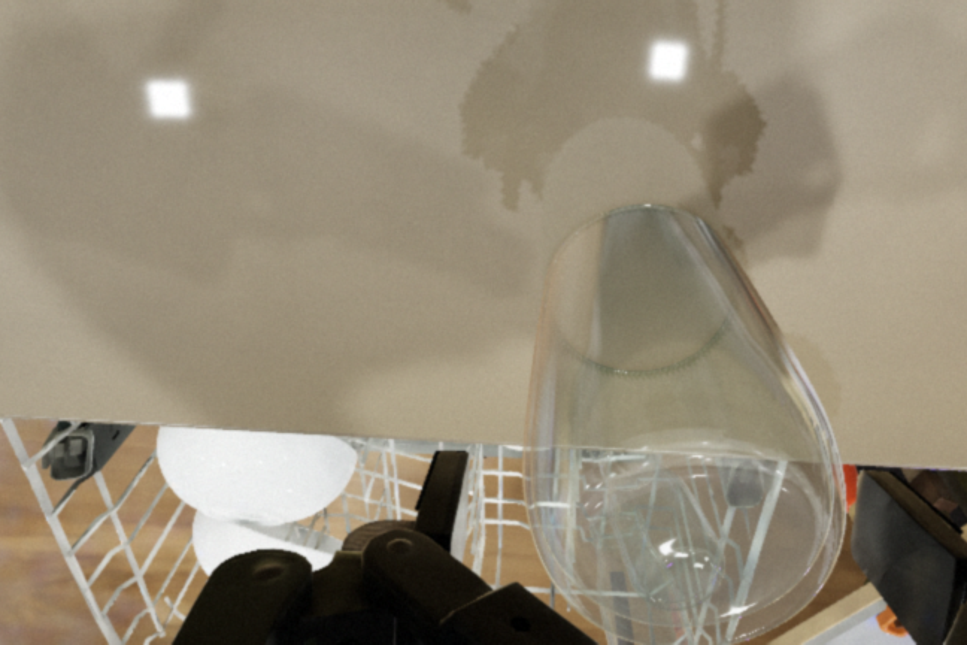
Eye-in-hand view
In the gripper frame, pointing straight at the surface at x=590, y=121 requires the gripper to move up.
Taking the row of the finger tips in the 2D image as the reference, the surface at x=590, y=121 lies above it.
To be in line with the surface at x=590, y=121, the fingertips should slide 1.3 centimetres left.
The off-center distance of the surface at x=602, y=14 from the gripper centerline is 1.1 centimetres left.
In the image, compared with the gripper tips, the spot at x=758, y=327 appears higher.
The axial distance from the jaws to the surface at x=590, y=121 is 6.3 centimetres.
